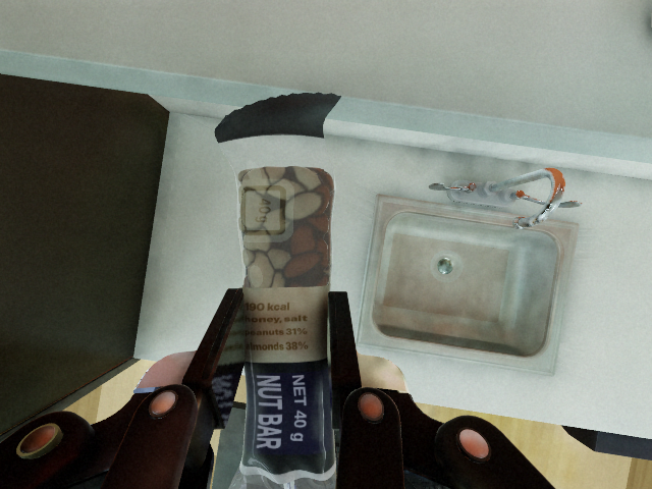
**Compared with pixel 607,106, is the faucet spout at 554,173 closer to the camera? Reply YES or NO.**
NO

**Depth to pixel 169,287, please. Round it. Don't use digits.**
Sixty-five centimetres

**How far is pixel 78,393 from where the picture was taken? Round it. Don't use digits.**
Fifty-one centimetres

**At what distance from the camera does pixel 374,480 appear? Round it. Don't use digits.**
Five centimetres

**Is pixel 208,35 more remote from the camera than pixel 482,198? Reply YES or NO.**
NO

